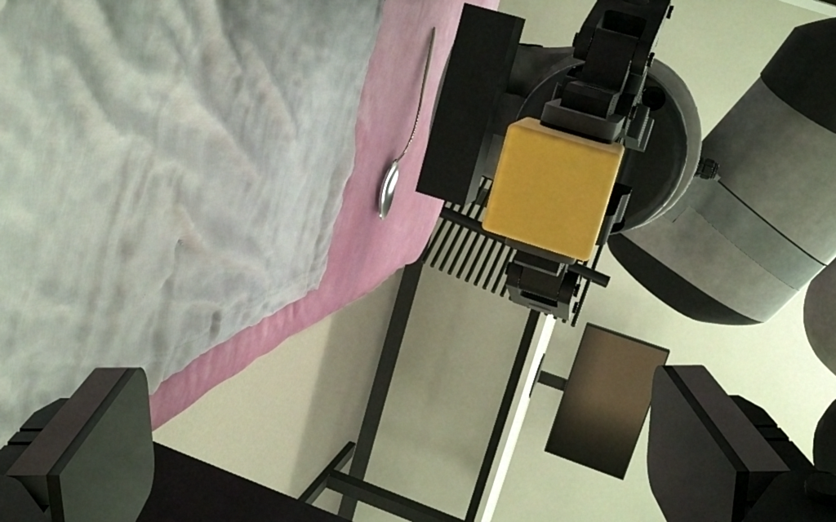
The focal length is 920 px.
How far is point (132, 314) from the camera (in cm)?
41.4
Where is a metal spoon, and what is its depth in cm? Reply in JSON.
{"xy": [388, 199], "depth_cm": 77.3}
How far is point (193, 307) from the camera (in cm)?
47.3
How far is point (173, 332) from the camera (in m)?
0.455
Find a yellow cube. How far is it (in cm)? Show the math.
Location: (553, 175)
Opposite edges: (533, 245), (567, 133)
Size in pixels = sqrt((567 - 533)**2 + (245 - 133)**2) = 117 px
Actual size ~ 3.2 cm
Distance = focal length * actual size / size in pixels = 920 * 3.2 / 117 = 25.2 cm
